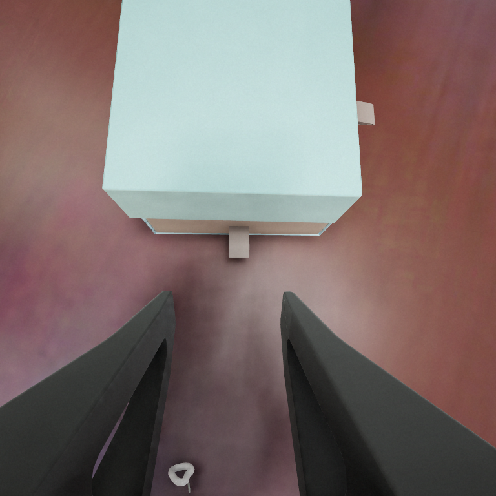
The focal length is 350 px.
The side of the gripper that the point at <316, 164> is on is the right.
The lateral move that lines the hand up with the point at <240, 135> is 5 millimeters right.
The camera depth at the point at <203, 183> is 126 millimeters.
The off-center distance of the point at <203, 183> from the gripper centerline is 9 millimeters left.
The approach-axis offset between the TCP and the point at <240, 135> is 47 millimeters.
